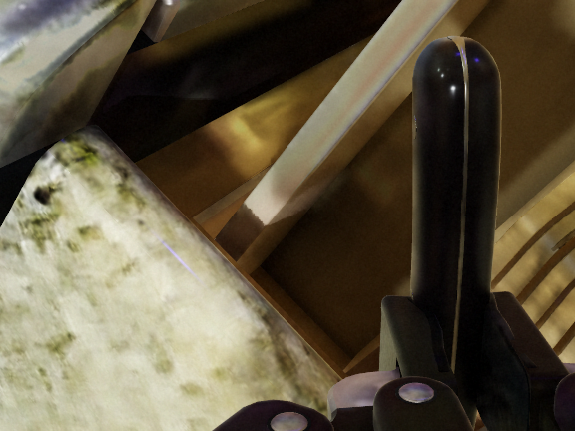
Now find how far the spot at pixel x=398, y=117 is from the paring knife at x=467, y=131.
25.2cm
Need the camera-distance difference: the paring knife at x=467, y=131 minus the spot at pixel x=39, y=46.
-12.5cm
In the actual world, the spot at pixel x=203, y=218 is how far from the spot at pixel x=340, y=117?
9.0cm
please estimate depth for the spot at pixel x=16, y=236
30.5cm
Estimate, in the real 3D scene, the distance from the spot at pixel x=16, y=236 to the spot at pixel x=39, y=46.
7.1cm
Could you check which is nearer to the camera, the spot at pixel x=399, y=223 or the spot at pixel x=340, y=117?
the spot at pixel x=340, y=117
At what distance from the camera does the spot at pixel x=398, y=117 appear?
39.2cm
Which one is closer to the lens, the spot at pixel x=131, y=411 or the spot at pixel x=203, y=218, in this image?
the spot at pixel x=131, y=411
